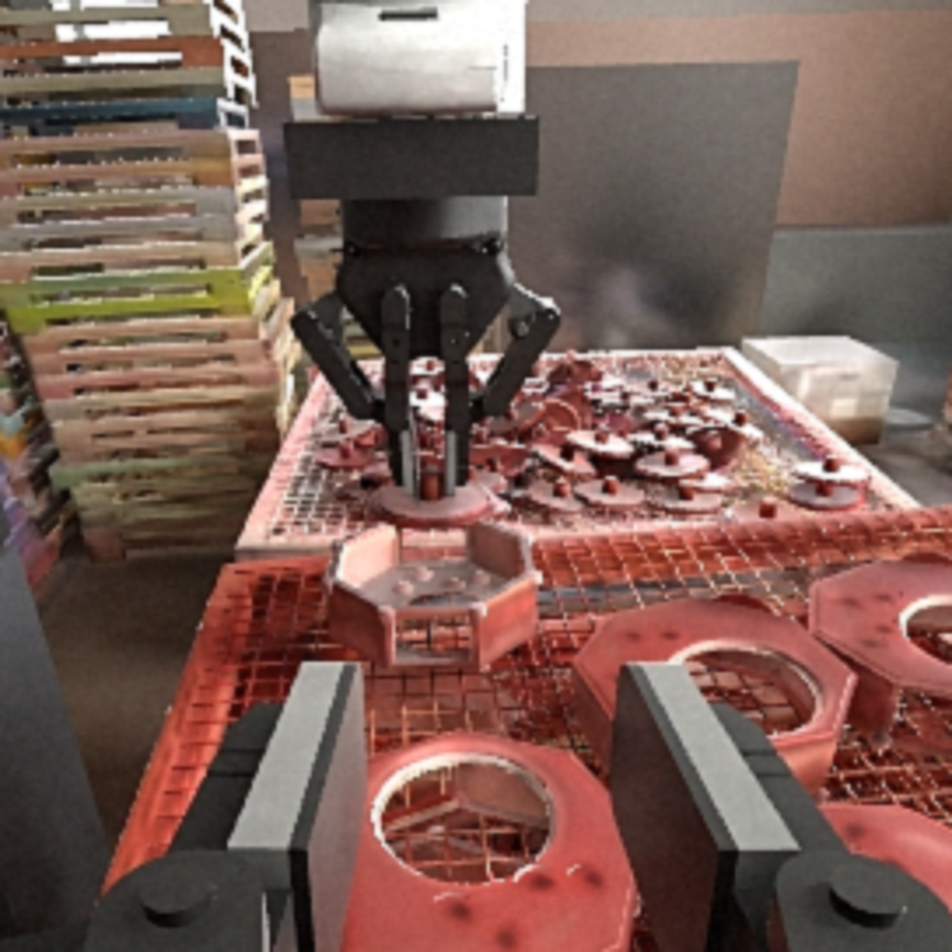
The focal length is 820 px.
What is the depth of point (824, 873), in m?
0.063
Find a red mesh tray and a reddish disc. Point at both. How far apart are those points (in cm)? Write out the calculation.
Red mesh tray: pixel (785, 544), depth ~ 53.9 cm
Reddish disc: pixel (432, 512), depth ~ 42.3 cm
Difference across the image ~ 23.1 cm
Depth difference = 53.9 - 42.3 = 11.6 cm
Total distance = sqrt(difference across the image**2 + depth difference**2) = sqrt(23.1**2 + 11.6**2) = 25.8 cm
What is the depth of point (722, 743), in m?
0.081
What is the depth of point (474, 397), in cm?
40.9
